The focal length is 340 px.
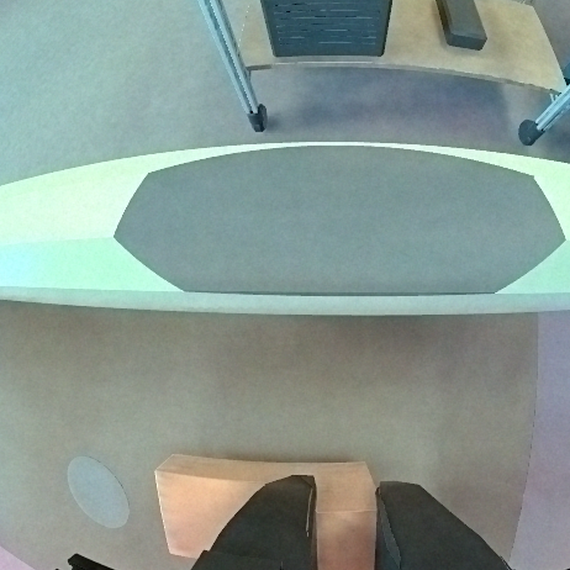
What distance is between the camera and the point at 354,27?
344 mm

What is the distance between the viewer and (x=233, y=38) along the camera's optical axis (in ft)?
1.187

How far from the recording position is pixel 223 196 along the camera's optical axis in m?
0.026

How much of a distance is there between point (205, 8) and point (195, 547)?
44.6cm

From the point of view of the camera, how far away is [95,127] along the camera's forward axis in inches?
26.48

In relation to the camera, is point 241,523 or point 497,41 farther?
point 497,41

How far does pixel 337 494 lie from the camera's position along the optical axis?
2.68 inches

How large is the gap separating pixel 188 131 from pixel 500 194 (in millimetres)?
708

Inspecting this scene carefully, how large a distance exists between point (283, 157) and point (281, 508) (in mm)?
63

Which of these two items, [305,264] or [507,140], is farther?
[507,140]

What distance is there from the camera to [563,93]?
346 millimetres

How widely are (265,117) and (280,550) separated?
641 mm

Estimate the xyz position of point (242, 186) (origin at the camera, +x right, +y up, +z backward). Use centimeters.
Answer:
(-0.3, 0.7, -2.4)

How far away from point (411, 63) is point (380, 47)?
2.14 inches

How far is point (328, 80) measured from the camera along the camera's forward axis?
0.591 m

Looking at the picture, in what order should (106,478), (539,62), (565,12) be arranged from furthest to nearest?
1. (565,12)
2. (539,62)
3. (106,478)

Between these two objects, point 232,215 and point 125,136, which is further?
point 125,136

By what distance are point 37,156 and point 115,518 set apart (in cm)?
93.9

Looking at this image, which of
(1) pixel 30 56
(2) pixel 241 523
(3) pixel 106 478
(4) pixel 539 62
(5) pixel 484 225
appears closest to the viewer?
(5) pixel 484 225

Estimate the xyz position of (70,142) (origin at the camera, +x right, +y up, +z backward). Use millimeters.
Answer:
(-540, 336, -682)

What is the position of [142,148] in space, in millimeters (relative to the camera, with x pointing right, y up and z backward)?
(-307, 278, -639)

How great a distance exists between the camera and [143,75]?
66.8cm

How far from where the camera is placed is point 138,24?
27.73 inches
